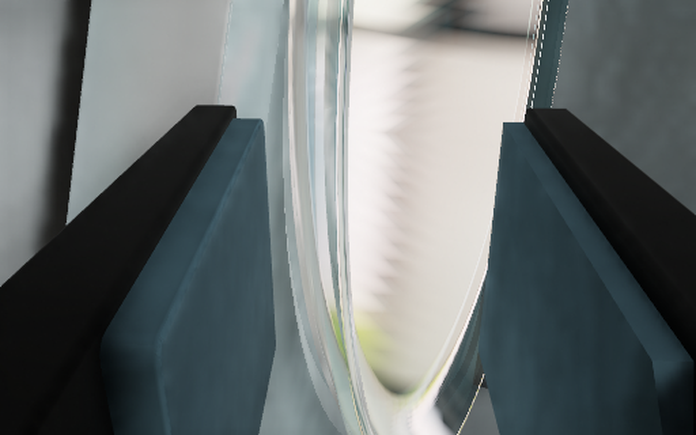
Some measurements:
- Of pixel (137, 97) and pixel (72, 234), which lies nearer to the camera? Use a full sentence.
- Between pixel (72, 234) and pixel (137, 97), the nearer to the camera turns out to be pixel (72, 234).
- Depth estimate for pixel (672, 6), please. Round it. Use a full sentence.
- The camera is separated from pixel (672, 6) by 30 centimeters.
- Judging from the image, how far is pixel (263, 343) from pixel (264, 420)? Round it. Use a full sentence.
- The straight-line distance between pixel (263, 343) and pixel (264, 420) is 6 centimeters.
- Could you check which is nearer to the camera, pixel (264, 420) or pixel (102, 163)? Use a full sentence.
- Comparing pixel (264, 420) with pixel (102, 163), the nearer to the camera is pixel (102, 163).
